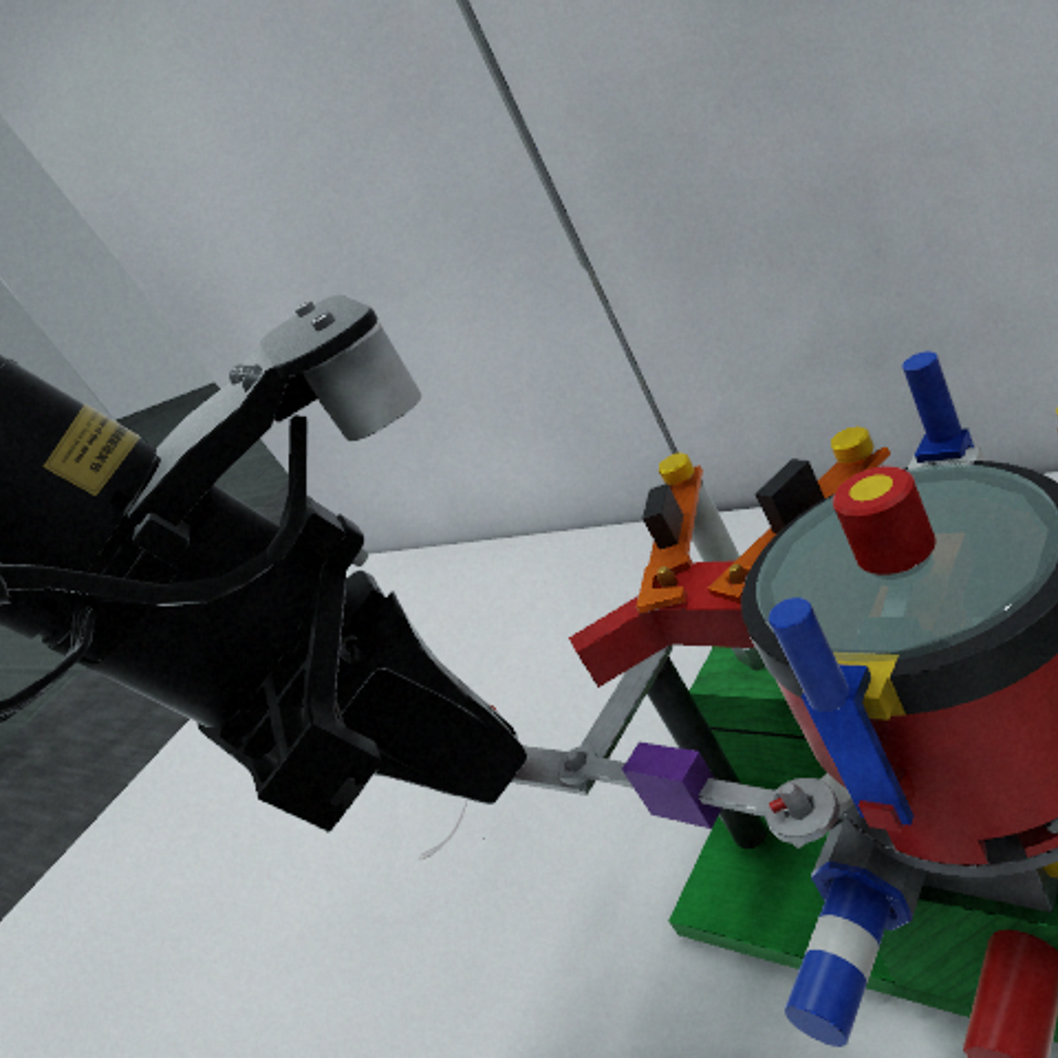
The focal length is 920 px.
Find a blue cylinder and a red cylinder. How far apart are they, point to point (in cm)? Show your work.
Blue cylinder: pixel (843, 948), depth ~ 23.4 cm
Red cylinder: pixel (1023, 973), depth ~ 23.3 cm
Gap across the image ~ 4.6 cm
Depth gap = 23.4 - 23.3 = 0.1 cm
Total distance = sqrt(gap across the image**2 + depth gap**2) = sqrt(4.6**2 + 0.1**2) = 4.6 cm
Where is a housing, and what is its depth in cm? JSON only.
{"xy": [854, 860], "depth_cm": 24.6}
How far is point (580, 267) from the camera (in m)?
0.54
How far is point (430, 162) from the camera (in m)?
0.54
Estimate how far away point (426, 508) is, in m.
0.76
